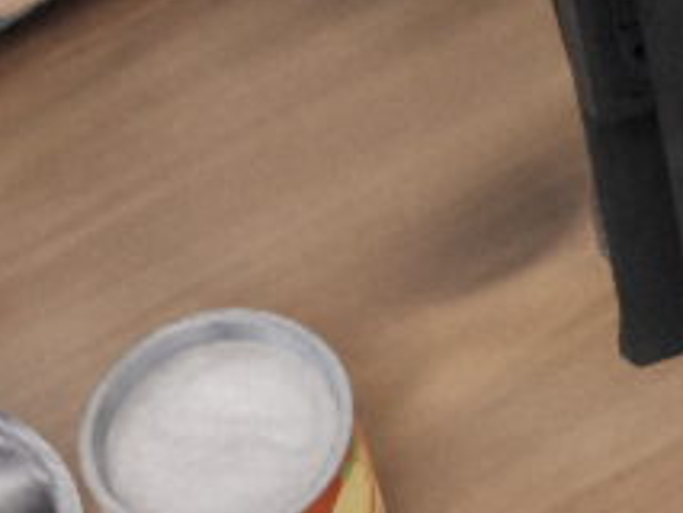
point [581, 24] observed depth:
18 inches
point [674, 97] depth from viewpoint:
17 inches
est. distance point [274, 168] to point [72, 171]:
2 inches
